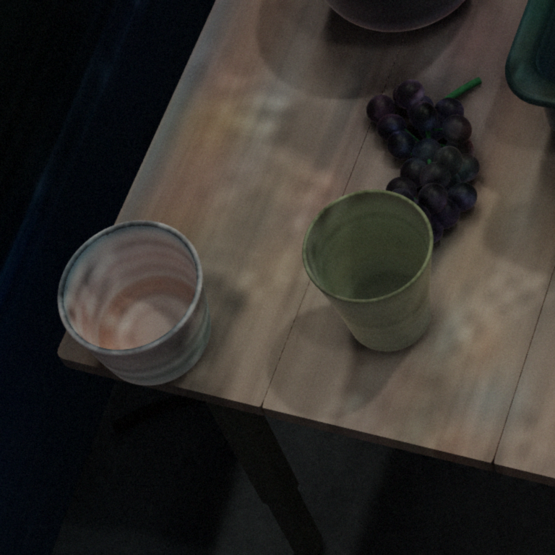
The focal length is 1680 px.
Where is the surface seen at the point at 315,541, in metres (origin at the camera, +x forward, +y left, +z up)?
(1.446, -0.033, -0.228)

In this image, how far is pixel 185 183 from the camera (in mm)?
1134

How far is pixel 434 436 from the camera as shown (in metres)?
1.001

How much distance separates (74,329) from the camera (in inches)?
40.55

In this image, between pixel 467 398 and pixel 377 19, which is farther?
pixel 377 19

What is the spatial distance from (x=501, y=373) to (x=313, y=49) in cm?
28.9

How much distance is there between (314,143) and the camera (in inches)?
44.41

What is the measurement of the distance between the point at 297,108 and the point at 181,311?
0.560ft

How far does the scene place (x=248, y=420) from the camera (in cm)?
122.8

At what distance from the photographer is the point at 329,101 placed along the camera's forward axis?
1.143m

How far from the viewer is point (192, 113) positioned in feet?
3.816

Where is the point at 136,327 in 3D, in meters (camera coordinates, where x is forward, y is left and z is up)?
(1.080, 0.091, -0.032)

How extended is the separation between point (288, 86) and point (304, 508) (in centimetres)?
40.6

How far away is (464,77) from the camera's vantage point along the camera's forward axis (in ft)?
3.705

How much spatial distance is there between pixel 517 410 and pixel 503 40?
27.8 centimetres

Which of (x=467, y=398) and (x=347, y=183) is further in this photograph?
(x=347, y=183)
